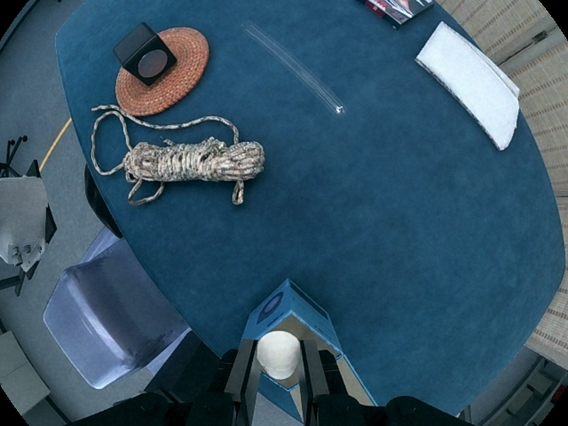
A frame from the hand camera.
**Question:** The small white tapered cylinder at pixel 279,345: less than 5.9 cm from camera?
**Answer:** No.

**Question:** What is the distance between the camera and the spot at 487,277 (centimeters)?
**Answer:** 26.0 cm from the camera.

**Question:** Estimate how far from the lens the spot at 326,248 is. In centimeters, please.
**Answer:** Around 26.0 cm.

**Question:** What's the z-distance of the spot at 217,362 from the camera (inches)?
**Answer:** Looks like 17.1 in.

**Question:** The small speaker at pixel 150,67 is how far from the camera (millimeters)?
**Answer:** About 213 mm.

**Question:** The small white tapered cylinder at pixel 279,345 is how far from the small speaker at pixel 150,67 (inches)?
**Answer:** Roughly 12.6 in in a straight line.

